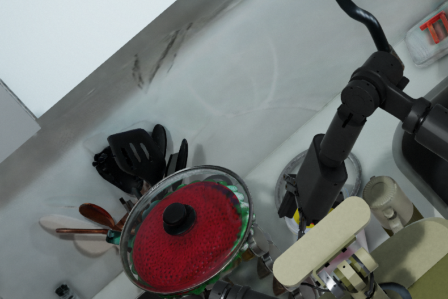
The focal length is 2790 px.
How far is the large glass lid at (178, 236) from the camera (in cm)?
441.6
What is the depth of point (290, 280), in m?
3.67
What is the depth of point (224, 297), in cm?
411.8
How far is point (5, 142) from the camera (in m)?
3.94
